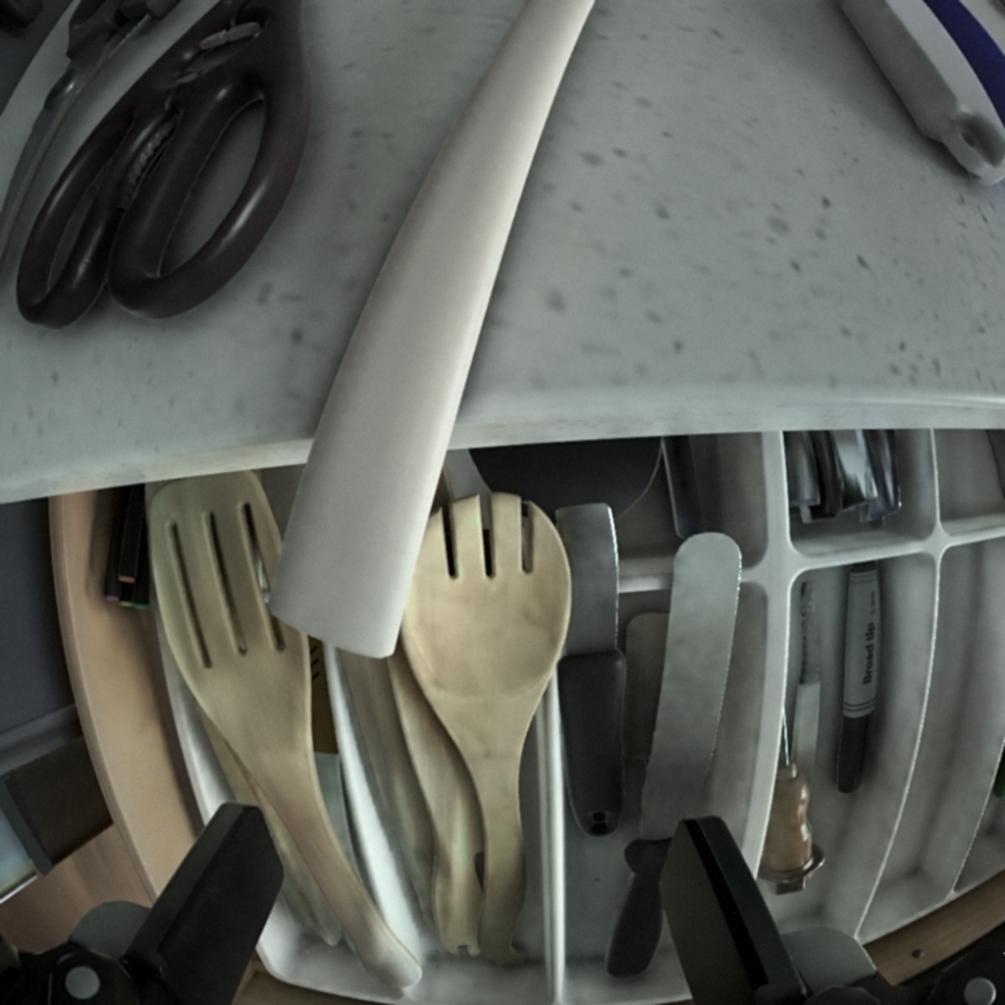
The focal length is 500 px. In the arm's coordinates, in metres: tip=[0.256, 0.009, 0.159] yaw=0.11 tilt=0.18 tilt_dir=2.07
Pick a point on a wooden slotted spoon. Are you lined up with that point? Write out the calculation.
Wooden slotted spoon: pixel (480, 635)
Where the gripper would land: (506, 663)
Offset right in the image ≈ -0.009 m
Offset up in the image ≈ 0.012 m
Image right, in the arm's axes = (cos(yaw), sin(yaw)) = (cos(0.11), sin(0.11)) = (0.994, 0.110)
Image up, in the arm's axes = (-sin(yaw), cos(yaw)) = (-0.110, 0.994)
Move = offset right × image right + offset up × image up = -0.009 × (0.994, 0.110) + 0.012 × (-0.110, 0.994) = (-0.010, 0.011) m
Goal = tip + move = (0.256, 0.009) + (-0.010, 0.011) = (0.246, 0.020) m
Length of the move = √((-0.010)² + 0.011²) = 0.015 m
Lined up (within 0.02 m)? 0.015 < 0.02, so yes
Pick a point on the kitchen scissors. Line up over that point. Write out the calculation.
Kitchen scissors: pixel (149, 106)
Where the gripper would land: (506, 663)
Offset right in the image ≈ -0.084 m
Offset up in the image ≈ 0.160 m
Image right, in the arm's axes = (cos(yaw), sin(yaw)) = (cos(0.11), sin(0.11)) = (0.994, 0.110)
Image up, in the arm's axes = (-sin(yaw), cos(yaw)) = (-0.110, 0.994)
Move = offset right × image right + offset up × image up = -0.084 × (0.994, 0.110) + 0.160 × (-0.110, 0.994) = (-0.101, 0.150) m
Goal = tip + move = (0.256, 0.009) + (-0.101, 0.150) = (0.155, 0.159) m
Length of the move = √((-0.101)² + 0.150²) = 0.181 m
Lined up before the move (within 0.02 m)? 0.181 ≥ 0.02, so no
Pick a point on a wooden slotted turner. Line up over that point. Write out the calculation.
Wooden slotted turner: pixel (255, 686)
Where the gripper would land: (506, 663)
Offset right in the image ≈ -0.096 m
Offset up in the image ≈ -0.013 m
Image right, in the arm's axes = (cos(yaw), sin(yaw)) = (cos(0.11), sin(0.11)) = (0.994, 0.110)
Image up, in the arm's axes = (-sin(yaw), cos(yaw)) = (-0.110, 0.994)
Move = offset right × image right + offset up × image up = -0.096 × (0.994, 0.110) + (-0.013) × (-0.110, 0.994) = (-0.094, -0.023) m
Goal = tip + move = (0.256, 0.009) + (-0.094, -0.023) = (0.162, -0.014) m
Length of the move = √((-0.094)² + (-0.023)²) = 0.097 m
Lined up before the move (within 0.02 m)? 0.097 ≥ 0.02, so no
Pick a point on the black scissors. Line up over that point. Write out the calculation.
Black scissors: pixel (9, 234)
Where the gripper would land: (506, 663)
Offset right in the image ≈ -0.155 m
Offset up in the image ≈ 0.146 m
Image right, in the arm's axes = (cos(yaw), sin(yaw)) = (cos(0.11), sin(0.11)) = (0.994, 0.110)
Image up, in the arm's axes = (-sin(yaw), cos(yaw)) = (-0.110, 0.994)
Move = offset right × image right + offset up × image up = -0.155 × (0.994, 0.110) + 0.146 × (-0.110, 0.994) = (-0.170, 0.128) m
Goal = tip + move = (0.256, 0.009) + (-0.170, 0.128) = (0.086, 0.137) m
Length of the move = √((-0.170)² + 0.128²) = 0.213 m
Lined up before the move (within 0.02 m)? 0.213 ≥ 0.02, so no
